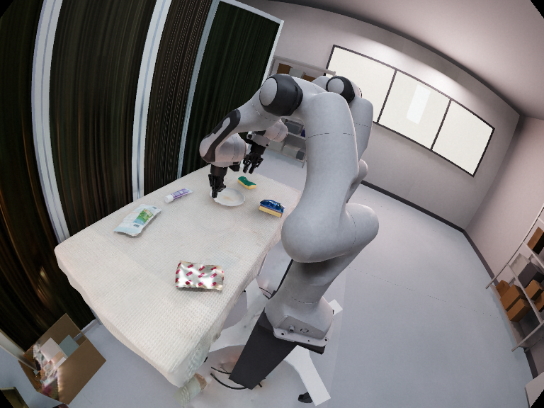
(1) Give me the depth of the foil packet at [185, 278]. Roughly is fine.
Solution: 61 cm
(2) The spot at [297, 107] closer than 80 cm to the lens?
Solution: Yes
(3) Distance from camera to the spot at [163, 360]: does it exceed 30 cm?
Solution: Yes
(4) Depth of the spot at [89, 283] from the viewer? Roughly is fine.
Solution: 49 cm
(5) More than 100 cm between the camera and the spot at [312, 86]?
Solution: No
(6) Please estimate how far the spot at [297, 107] lies from the foil packet at [185, 278]. Roughly is fine.
Solution: 55 cm
(7) What's the range from the camera to the spot at [333, 263]? Roughly is fine.
Solution: 49 cm
